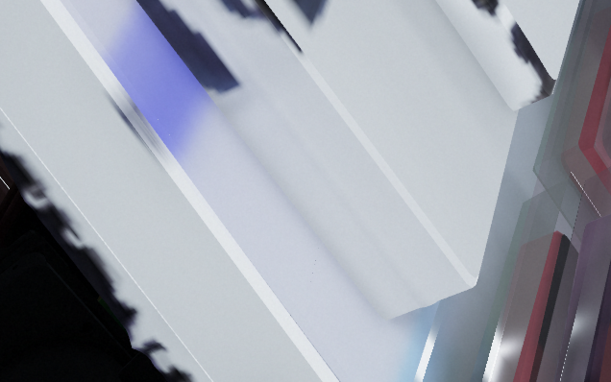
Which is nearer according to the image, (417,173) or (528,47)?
(417,173)

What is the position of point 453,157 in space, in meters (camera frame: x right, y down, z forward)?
(0.045, -0.010, 0.715)

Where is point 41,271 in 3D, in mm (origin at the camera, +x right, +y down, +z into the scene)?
(-91, 28, 815)

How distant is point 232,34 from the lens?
2.165 feet

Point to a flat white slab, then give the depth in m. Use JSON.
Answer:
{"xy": [391, 110], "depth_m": 0.691}

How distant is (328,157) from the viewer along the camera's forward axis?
67.9 centimetres

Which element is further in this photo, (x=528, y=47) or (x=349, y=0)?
(x=528, y=47)

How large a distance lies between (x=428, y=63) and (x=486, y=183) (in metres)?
0.041

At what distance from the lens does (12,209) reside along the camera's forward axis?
0.939 m

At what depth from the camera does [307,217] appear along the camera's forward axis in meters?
0.694

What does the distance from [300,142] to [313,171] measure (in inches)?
0.42

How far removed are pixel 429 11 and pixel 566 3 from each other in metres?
0.069

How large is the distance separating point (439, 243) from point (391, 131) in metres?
0.036

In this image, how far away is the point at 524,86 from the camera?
2.480 feet

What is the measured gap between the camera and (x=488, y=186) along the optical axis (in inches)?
28.66

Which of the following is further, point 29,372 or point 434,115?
point 29,372

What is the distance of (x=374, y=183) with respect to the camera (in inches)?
26.81

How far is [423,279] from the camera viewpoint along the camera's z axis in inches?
27.52
